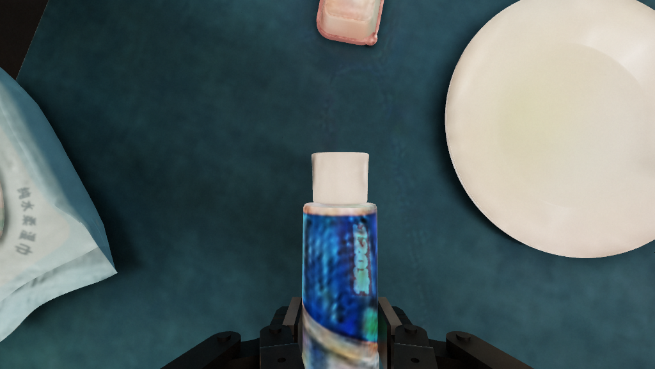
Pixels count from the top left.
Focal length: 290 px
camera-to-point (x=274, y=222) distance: 24 cm
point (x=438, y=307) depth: 23 cm
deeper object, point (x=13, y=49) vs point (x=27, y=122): point (x=13, y=49)
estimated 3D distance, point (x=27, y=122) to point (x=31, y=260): 10 cm
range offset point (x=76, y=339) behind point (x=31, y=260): 4 cm
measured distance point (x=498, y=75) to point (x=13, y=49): 51 cm
